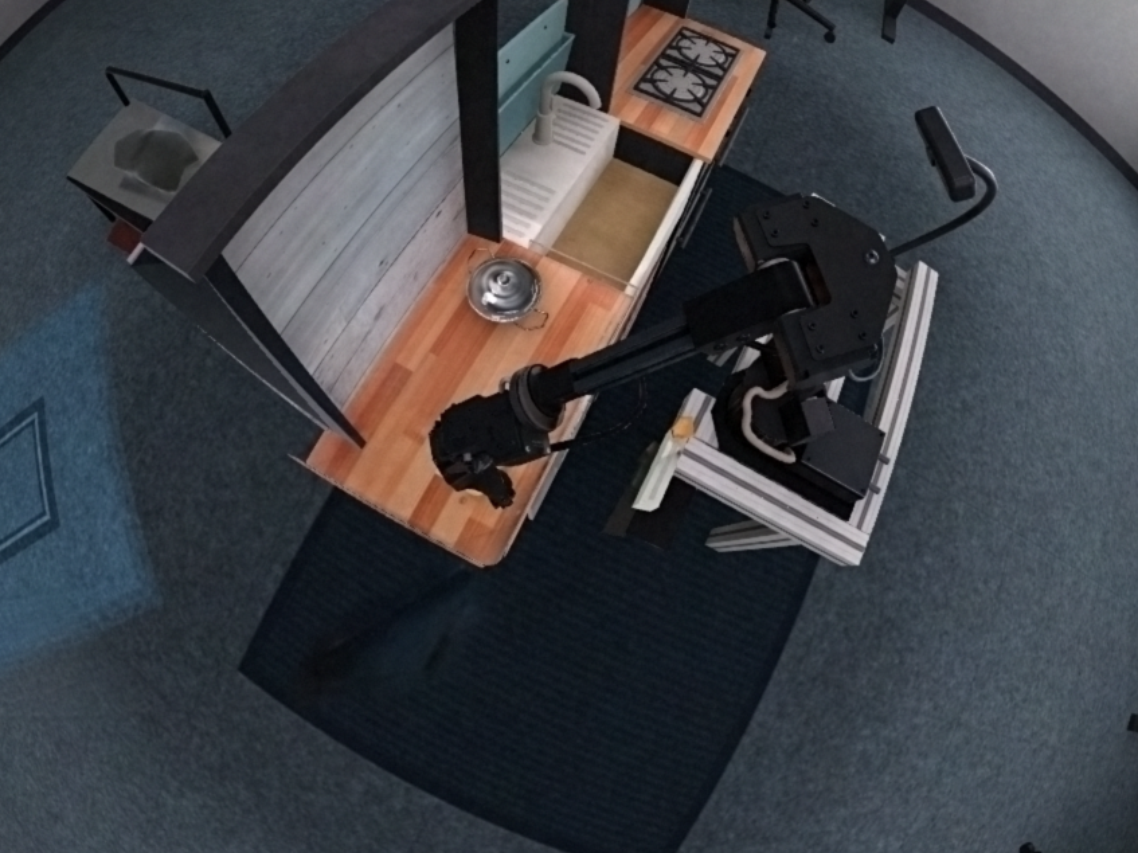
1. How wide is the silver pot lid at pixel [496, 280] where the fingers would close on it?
91 mm
